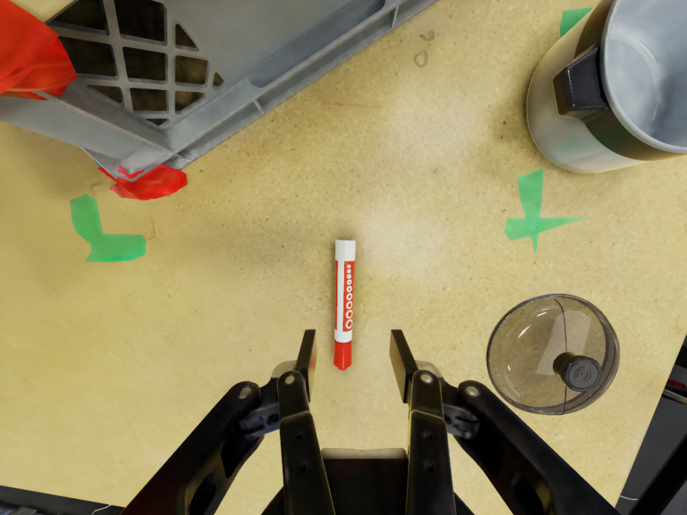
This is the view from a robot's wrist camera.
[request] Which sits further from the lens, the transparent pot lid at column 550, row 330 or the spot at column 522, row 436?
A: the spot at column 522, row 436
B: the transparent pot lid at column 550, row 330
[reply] B
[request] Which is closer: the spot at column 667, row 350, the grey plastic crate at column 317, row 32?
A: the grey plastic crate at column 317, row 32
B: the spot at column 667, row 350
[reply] A
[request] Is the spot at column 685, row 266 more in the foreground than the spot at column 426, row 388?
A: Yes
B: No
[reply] B
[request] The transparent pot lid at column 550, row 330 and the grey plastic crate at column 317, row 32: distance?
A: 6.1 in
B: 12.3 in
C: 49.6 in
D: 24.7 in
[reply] B
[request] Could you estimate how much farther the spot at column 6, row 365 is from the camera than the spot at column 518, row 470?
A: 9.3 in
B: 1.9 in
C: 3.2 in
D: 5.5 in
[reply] D
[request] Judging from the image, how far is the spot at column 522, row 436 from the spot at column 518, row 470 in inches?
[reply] 0.4 in
